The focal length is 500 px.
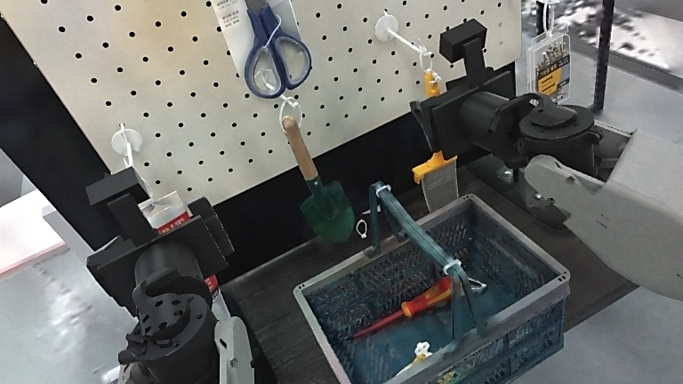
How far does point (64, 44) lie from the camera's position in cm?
50.6

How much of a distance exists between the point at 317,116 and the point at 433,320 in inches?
14.08

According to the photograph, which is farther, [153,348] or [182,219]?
[182,219]

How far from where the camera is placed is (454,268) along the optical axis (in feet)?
1.656

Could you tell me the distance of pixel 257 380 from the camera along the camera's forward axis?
29.97 inches

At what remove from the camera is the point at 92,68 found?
528mm

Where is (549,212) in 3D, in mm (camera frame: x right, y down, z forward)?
(361, 36, 868)

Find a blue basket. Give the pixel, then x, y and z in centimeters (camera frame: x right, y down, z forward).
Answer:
(493, 328), at (17.5, 15.7, 57.4)

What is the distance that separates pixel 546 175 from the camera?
0.429 meters

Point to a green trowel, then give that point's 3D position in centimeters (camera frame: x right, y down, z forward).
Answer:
[340, 220], at (-0.2, 4.0, 69.1)

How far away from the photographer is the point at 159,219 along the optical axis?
0.551m

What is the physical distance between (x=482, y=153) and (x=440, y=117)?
50.0cm

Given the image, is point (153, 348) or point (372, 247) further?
point (372, 247)

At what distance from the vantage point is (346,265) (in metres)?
0.691

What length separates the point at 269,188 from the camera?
0.839 m

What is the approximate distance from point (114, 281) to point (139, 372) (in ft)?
0.397

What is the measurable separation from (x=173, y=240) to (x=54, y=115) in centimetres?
27.9

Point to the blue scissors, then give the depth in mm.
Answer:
(267, 30), 492 mm

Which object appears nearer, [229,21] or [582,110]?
[582,110]

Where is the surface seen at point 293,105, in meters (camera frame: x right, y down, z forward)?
(-0.053, -0.096, 0.551)

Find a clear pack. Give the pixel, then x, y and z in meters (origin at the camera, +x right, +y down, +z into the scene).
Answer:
(542,64), at (0.268, -0.171, 0.666)
